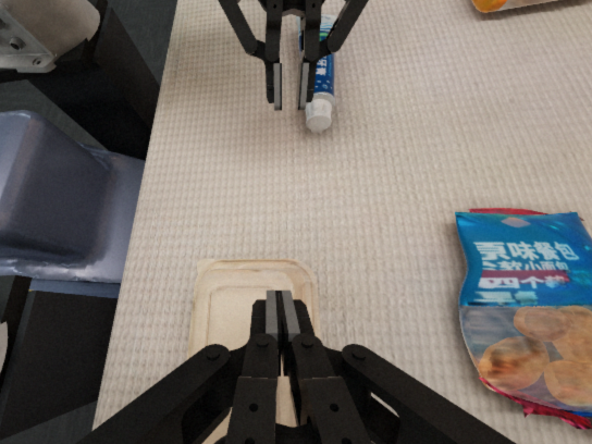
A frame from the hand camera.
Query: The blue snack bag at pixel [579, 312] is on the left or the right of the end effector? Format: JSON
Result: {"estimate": "right"}
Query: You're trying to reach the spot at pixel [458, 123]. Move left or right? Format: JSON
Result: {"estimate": "right"}
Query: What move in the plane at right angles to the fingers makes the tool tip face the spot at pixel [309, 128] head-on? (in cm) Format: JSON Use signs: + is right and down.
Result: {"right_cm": 4.8, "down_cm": -10.5}
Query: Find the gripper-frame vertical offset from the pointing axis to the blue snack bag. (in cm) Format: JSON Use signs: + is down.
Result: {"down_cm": 3.4}
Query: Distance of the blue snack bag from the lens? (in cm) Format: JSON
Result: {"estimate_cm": 19.7}
